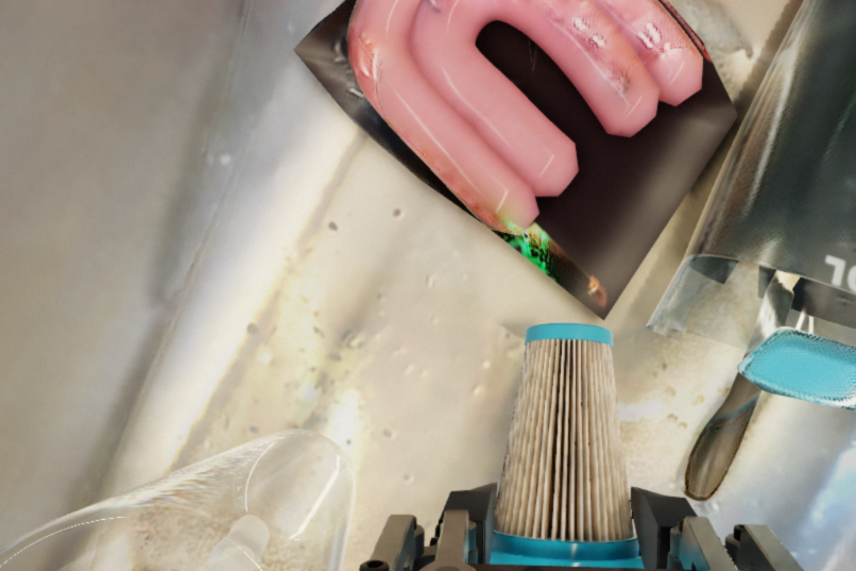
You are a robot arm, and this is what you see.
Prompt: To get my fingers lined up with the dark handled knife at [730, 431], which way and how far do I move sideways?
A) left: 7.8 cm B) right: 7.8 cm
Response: B

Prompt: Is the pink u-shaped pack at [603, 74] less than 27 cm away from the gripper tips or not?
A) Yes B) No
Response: A

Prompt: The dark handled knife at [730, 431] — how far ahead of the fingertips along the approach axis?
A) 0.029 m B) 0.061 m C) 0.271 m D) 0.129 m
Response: B

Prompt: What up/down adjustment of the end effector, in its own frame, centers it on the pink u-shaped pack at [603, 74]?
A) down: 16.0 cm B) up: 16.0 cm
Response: B

